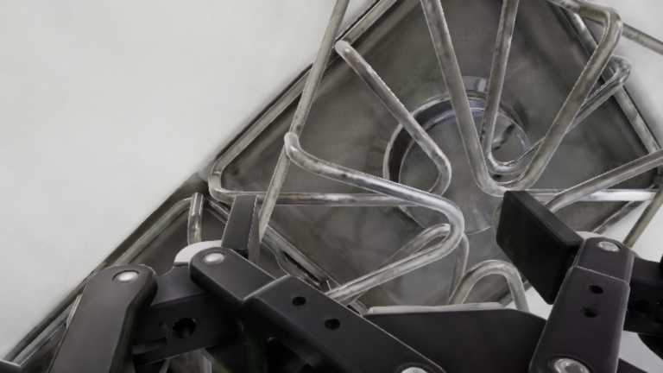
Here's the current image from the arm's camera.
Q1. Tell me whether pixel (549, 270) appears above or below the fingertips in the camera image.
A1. below

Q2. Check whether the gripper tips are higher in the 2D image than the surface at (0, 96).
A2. no

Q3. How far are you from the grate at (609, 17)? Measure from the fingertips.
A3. around 12.8 cm

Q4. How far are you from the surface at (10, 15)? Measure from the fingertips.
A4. around 20.1 cm

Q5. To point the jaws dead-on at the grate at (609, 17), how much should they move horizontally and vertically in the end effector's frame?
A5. 10.4 cm to the right and 6.3 cm up

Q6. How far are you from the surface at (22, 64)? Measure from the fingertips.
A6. around 19.6 cm

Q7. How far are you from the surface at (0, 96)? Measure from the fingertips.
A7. around 20.6 cm

